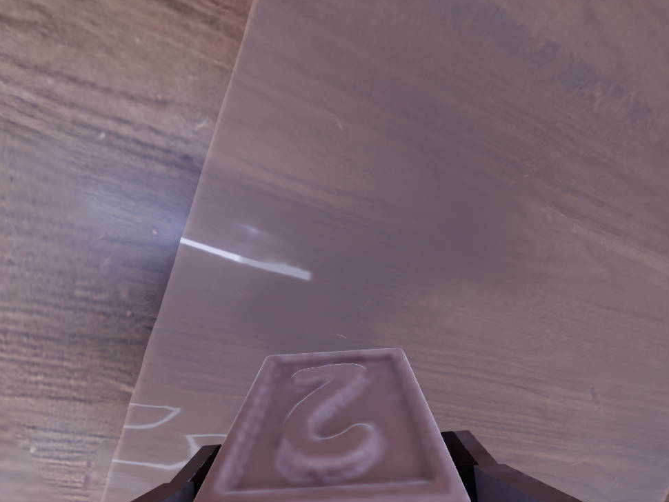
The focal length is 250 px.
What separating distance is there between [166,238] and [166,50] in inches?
3.33

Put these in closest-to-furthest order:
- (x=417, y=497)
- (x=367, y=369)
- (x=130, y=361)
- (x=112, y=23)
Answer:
(x=417, y=497) → (x=367, y=369) → (x=112, y=23) → (x=130, y=361)

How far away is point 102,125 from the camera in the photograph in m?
0.12

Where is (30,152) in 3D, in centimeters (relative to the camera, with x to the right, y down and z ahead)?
(-13.3, -4.3, 11.3)

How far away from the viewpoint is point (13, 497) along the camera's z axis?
0.449 feet

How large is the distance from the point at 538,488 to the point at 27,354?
0.21 m

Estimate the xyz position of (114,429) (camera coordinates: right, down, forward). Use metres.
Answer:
(-0.123, 0.101, 0.139)

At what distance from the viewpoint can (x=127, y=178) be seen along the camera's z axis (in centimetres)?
12.0

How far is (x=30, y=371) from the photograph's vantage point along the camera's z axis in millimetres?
128

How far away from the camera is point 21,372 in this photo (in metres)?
0.13

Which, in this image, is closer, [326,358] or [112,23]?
[326,358]

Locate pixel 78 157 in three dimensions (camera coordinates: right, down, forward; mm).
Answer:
(-116, -42, 116)

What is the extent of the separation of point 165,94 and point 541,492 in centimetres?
18.3

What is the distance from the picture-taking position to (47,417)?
13.3 cm

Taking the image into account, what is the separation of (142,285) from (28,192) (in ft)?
0.20

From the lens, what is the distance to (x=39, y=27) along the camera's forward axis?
0.11m

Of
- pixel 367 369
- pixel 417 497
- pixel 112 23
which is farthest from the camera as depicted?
pixel 112 23

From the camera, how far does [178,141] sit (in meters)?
0.12

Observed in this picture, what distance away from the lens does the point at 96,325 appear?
12.9 cm

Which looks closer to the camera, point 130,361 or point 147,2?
point 147,2

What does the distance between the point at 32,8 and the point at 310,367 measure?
18.1 centimetres

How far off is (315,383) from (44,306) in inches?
5.69

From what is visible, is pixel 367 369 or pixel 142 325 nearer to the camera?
pixel 367 369
